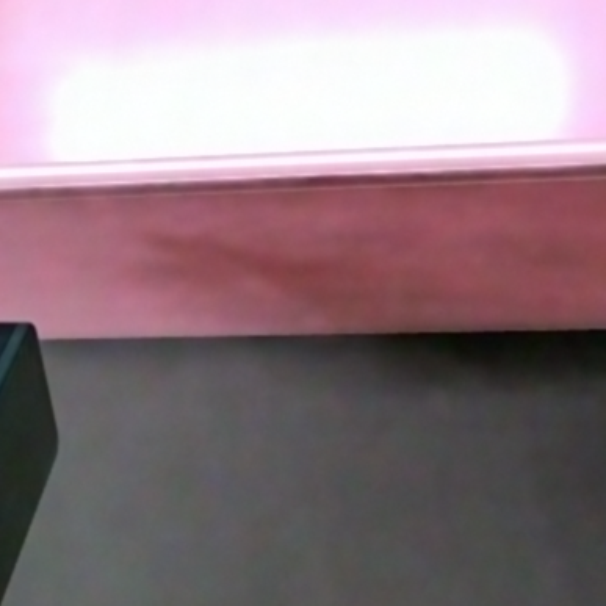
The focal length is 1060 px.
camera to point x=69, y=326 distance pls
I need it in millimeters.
241mm
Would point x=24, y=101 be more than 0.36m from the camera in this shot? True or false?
False
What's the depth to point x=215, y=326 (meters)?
0.237m
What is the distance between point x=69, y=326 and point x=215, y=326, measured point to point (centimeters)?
3.3cm
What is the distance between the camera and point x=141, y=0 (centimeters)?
28.3cm
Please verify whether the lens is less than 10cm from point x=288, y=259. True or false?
False
